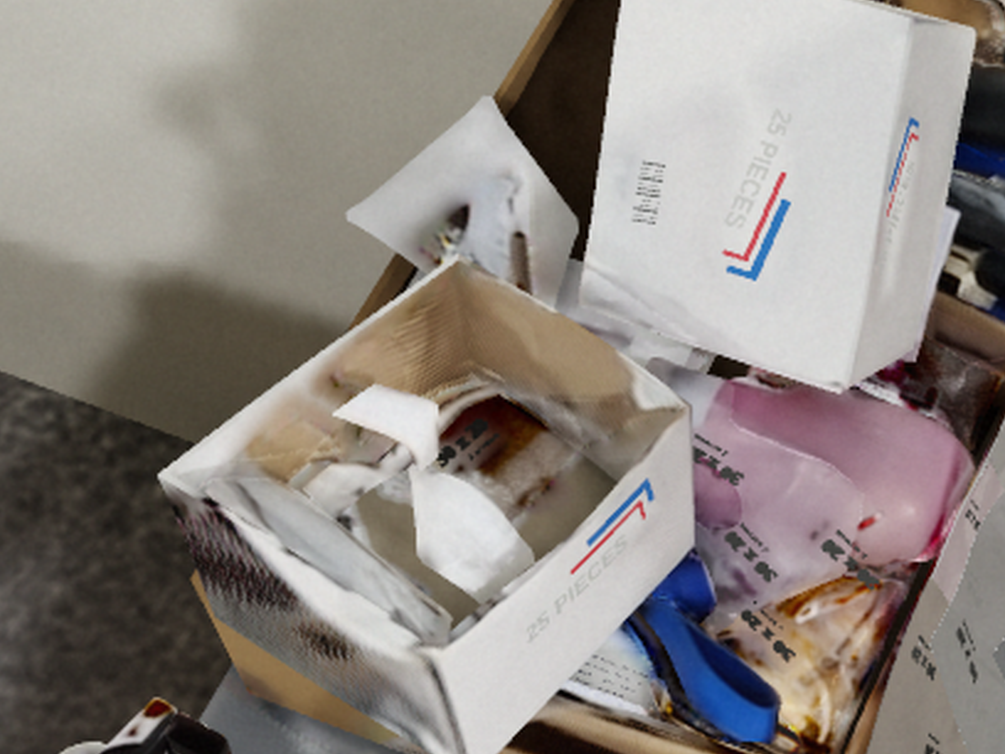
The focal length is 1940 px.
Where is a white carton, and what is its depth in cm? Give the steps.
Location: (474, 501)
Edges: (281, 662), (593, 335)
Size in pixels = √((593 − 281)² + (662 − 335)²) = 452 px
Actual size ≈ 16.8 cm
Depth = focal length × actual size ÷ size in pixels = 1940 × 16.8 ÷ 452 = 72.1 cm
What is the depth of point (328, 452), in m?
0.743
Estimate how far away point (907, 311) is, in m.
0.773
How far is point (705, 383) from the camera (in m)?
0.747
